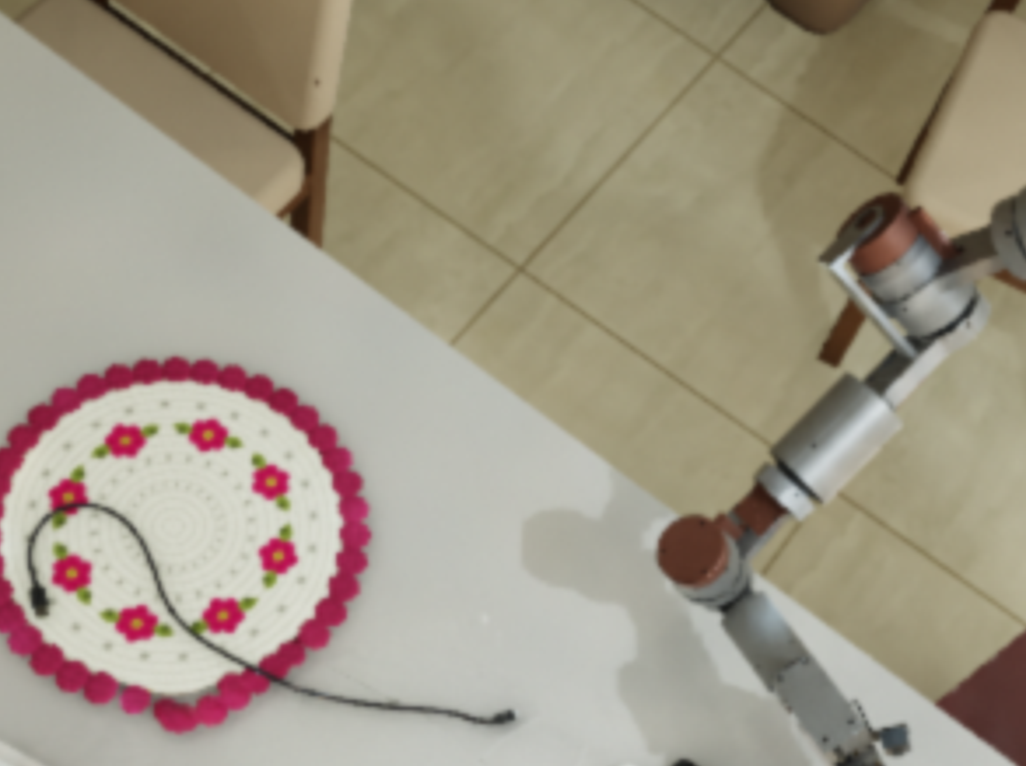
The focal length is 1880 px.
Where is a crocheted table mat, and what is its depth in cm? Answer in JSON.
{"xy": [166, 463], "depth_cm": 185.2}
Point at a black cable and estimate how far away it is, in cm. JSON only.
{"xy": [40, 592], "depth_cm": 176.2}
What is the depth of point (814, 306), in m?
3.010
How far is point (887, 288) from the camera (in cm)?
168.8
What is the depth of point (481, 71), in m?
3.110
